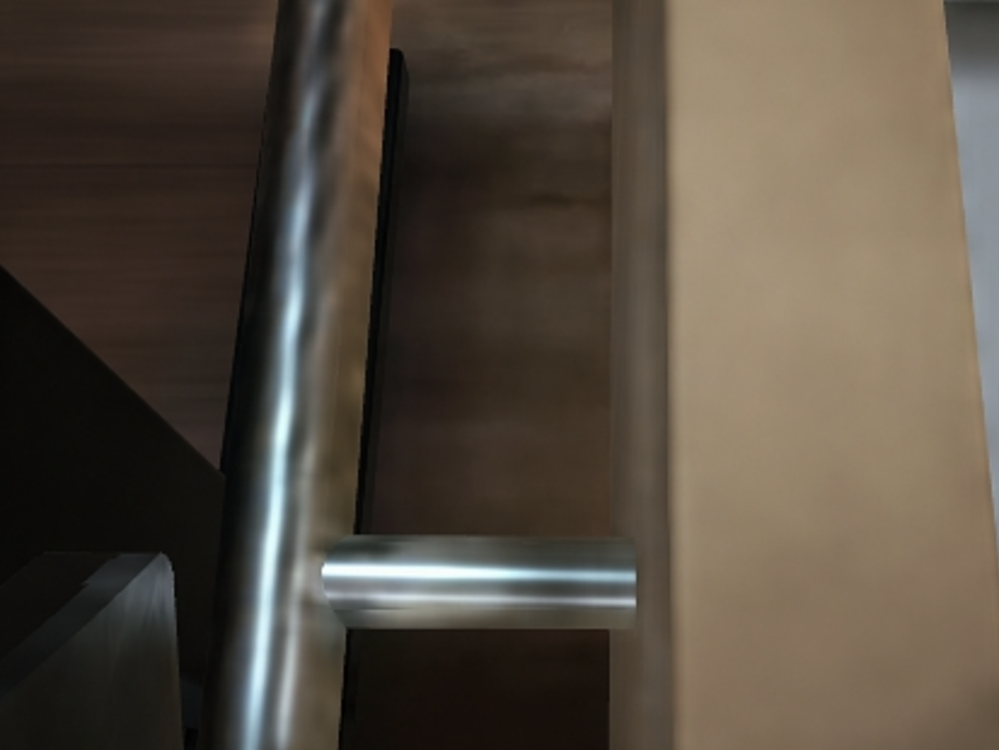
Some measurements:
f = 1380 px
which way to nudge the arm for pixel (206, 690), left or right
left
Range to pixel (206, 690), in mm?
roughly 119 millimeters
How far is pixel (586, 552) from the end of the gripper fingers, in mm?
roughly 34 millimeters
